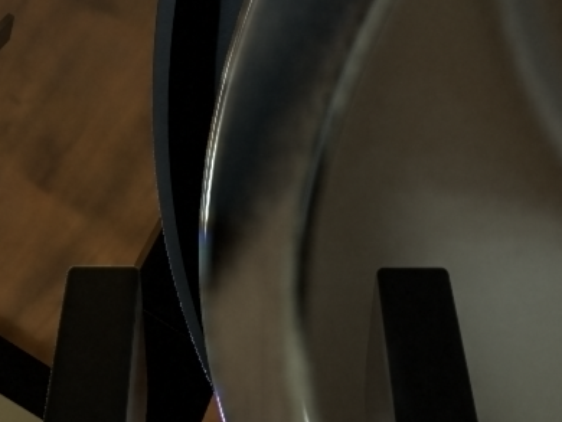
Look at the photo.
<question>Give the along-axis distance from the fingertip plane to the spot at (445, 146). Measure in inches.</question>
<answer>approximately 3.1 inches</answer>
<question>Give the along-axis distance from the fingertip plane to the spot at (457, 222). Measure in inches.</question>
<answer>approximately 2.7 inches</answer>
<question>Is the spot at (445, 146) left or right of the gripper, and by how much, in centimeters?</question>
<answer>right by 3.7 centimeters</answer>
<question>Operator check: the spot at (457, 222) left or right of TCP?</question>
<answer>right</answer>
